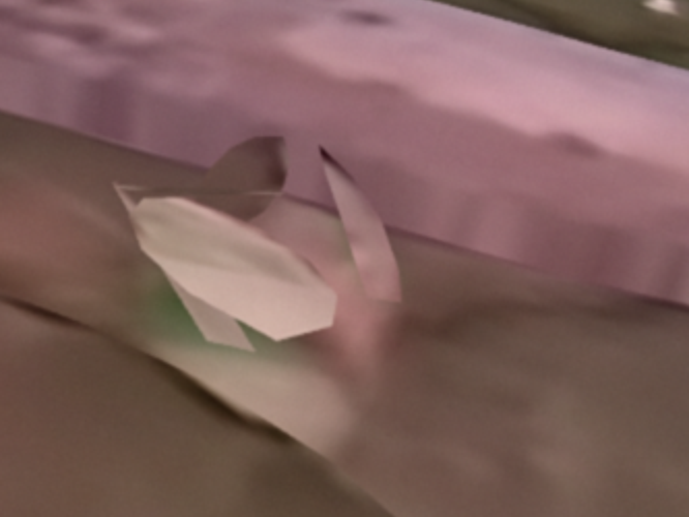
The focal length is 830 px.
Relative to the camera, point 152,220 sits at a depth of 114 mm.
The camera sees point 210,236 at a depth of 113 mm.
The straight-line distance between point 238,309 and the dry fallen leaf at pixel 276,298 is 6 mm.
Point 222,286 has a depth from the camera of 99 mm.
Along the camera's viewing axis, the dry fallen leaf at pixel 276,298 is 99 mm out.
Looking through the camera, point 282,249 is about 114 mm away.
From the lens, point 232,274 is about 103 mm away.
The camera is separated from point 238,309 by 94 mm.
